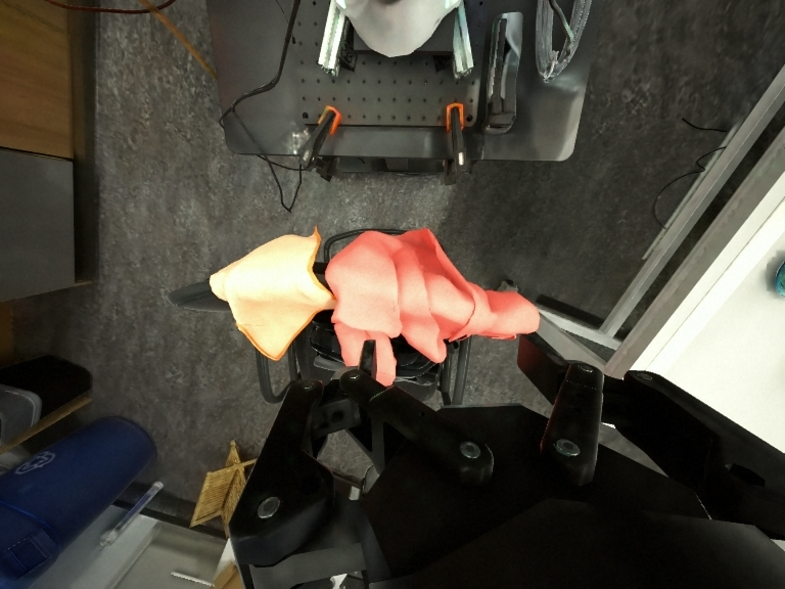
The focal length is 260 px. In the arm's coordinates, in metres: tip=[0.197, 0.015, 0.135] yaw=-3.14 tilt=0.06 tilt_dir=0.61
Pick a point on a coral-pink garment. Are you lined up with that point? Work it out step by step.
Coral-pink garment: at (428, 296)
Going straight down, the gripper lands at: (425, 283)
Error right in the image ≈ 0.004 m
Error up in the image ≈ -0.015 m
Image right, in the arm's axes = (cos(yaw), sin(yaw)) = (cos(-3.14), sin(-3.14)) = (-1.000, -0.002)
Image up, in the arm's axes = (-sin(yaw), cos(yaw)) = (0.002, -1.000)
Move = error right · image right + error up · image up = 0.004 · (-1.000, -0.002) + (-0.015) · (0.002, -1.000) = (-0.004, 0.015) m
Goal = tip + move = (0.197, 0.015) + (-0.004, 0.015) = (0.193, 0.030) m
Distance to move = √((-0.004)² + 0.015²) = 0.016 m
Lined up (within 0.02 m)? 0.016 < 0.02, so yes
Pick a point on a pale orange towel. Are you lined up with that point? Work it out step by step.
Pale orange towel: at (273, 307)
Going straight down, the gripper lands at: (425, 283)
Error right in the image ≈ -0.227 m
Error up in the image ≈ -0.044 m
Image right, in the arm's axes = (cos(yaw), sin(yaw)) = (cos(-3.14), sin(-3.14)) = (-1.000, -0.002)
Image up, in the arm's axes = (-sin(yaw), cos(yaw)) = (0.002, -1.000)
Move = error right · image right + error up · image up = -0.227 · (-1.000, -0.002) + (-0.044) · (0.002, -1.000) = (0.227, 0.044) m
Goal = tip + move = (0.197, 0.015) + (0.227, 0.044) = (0.424, 0.059) m
Distance to move = √(0.227² + 0.044²) = 0.231 m
Lined up (within 0.02 m)? 0.231 ≥ 0.02, so no
